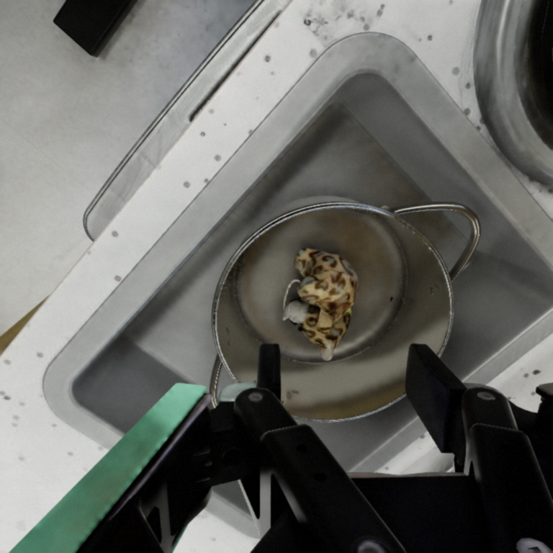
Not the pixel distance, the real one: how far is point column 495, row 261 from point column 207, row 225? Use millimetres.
183
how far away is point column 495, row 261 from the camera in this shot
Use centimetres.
26.5
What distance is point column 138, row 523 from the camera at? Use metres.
0.074
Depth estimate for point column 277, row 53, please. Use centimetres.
17.6
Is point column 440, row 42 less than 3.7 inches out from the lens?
No
